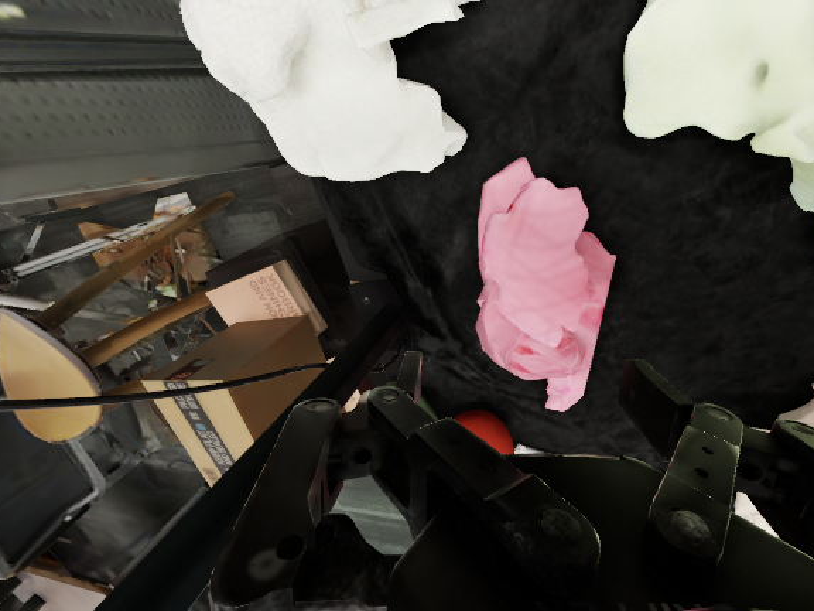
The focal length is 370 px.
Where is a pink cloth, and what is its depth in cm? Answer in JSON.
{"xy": [570, 266], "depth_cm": 30.9}
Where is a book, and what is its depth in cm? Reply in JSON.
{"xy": [260, 290], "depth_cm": 88.6}
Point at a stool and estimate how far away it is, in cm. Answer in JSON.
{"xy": [34, 359], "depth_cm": 87.2}
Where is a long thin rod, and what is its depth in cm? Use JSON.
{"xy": [40, 304], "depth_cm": 126.1}
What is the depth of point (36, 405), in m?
0.14
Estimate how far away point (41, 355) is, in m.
0.85
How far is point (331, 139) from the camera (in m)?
0.29
